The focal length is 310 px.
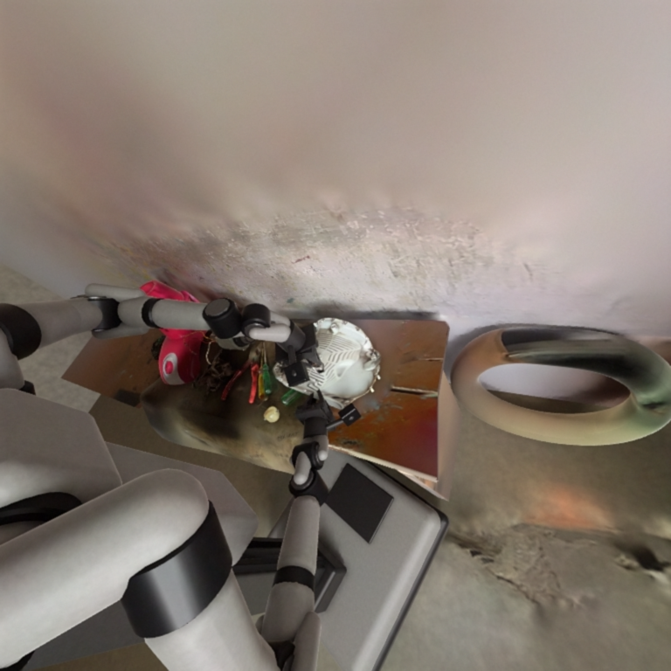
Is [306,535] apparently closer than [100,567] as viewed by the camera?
No

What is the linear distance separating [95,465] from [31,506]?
67mm

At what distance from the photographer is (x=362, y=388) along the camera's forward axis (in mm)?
780

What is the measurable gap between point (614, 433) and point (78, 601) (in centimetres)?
111.7

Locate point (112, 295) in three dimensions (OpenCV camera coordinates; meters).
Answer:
(-0.456, -0.081, 0.625)

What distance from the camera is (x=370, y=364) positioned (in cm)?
80.9

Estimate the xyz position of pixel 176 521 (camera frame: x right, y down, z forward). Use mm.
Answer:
(-130, 152, 250)

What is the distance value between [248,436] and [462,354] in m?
0.68

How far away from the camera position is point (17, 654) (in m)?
0.22

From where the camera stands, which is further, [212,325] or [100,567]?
[212,325]

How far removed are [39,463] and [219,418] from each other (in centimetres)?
72.4

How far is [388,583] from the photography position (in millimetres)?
847

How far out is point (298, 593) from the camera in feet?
1.42

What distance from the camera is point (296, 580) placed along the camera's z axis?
446 mm

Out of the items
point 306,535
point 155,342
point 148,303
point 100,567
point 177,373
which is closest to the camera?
point 100,567

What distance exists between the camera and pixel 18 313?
1.437 feet

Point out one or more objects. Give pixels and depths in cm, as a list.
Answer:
- red handled pliers (253, 354): 104.0 cm
- brown cloth rag (217, 375): 107.2 cm
- large oval ring (499, 350): 75.1 cm

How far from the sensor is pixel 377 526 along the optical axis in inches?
36.45
